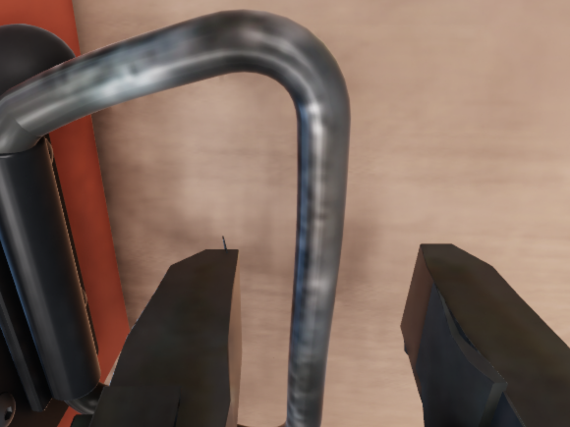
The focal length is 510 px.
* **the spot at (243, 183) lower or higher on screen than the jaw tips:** higher
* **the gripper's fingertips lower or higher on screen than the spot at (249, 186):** lower
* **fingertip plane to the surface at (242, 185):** 35 millimetres
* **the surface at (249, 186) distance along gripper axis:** 35 millimetres
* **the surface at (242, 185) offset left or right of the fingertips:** left by 19 millimetres
